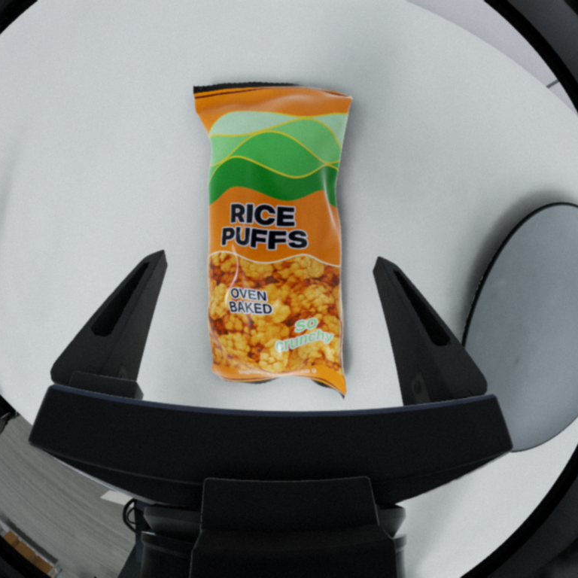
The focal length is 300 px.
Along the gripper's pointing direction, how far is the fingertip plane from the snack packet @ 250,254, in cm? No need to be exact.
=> 3 centimetres
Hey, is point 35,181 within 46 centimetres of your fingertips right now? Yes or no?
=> Yes
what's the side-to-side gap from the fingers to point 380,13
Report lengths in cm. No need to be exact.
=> Right: 9 centimetres
